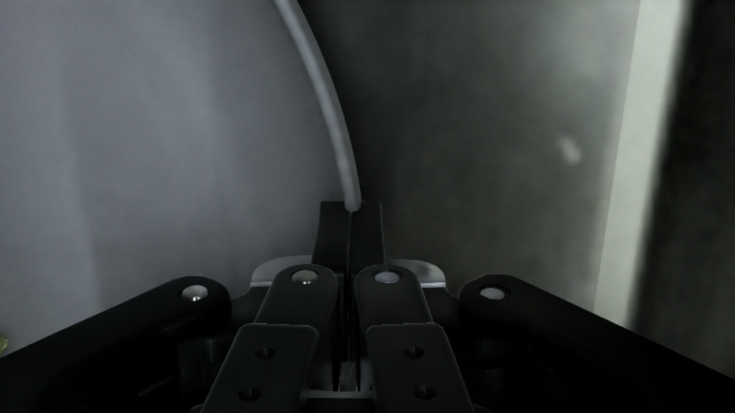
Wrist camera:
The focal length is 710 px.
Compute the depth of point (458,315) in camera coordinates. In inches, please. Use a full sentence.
The camera sees point (458,315) at a depth of 5 inches.
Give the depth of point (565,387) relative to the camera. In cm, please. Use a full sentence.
From the viewpoint of this photo, point (565,387) is 12 centimetres away.
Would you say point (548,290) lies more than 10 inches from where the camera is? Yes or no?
No
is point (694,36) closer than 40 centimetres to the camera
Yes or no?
Yes
